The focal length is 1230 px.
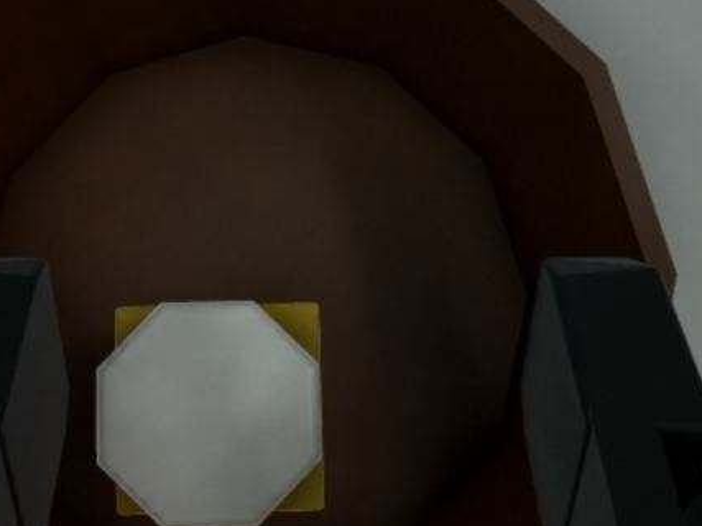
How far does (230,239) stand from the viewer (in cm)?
17.0

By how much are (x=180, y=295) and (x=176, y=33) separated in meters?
0.036

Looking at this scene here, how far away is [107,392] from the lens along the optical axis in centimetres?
10.3

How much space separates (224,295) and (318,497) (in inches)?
2.21

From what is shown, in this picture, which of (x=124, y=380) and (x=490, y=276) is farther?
(x=490, y=276)

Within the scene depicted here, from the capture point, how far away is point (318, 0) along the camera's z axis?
6.21 inches

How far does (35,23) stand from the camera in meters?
0.146

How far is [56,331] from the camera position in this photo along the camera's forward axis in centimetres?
9.6

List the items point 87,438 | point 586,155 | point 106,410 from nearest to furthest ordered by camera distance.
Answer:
point 106,410, point 586,155, point 87,438

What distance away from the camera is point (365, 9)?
0.157 m

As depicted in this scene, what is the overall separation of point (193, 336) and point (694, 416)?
0.043m

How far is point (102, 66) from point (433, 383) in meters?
0.063

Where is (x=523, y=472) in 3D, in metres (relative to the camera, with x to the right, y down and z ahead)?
(0.021, 0.026, 0.153)

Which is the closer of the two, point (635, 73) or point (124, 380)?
point (124, 380)

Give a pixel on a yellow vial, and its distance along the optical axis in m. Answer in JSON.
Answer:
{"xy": [217, 408], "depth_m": 0.103}

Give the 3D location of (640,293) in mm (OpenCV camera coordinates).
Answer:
(21, 2, 89)

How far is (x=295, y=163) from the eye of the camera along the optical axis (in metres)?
0.172

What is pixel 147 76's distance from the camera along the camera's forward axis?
0.172 metres
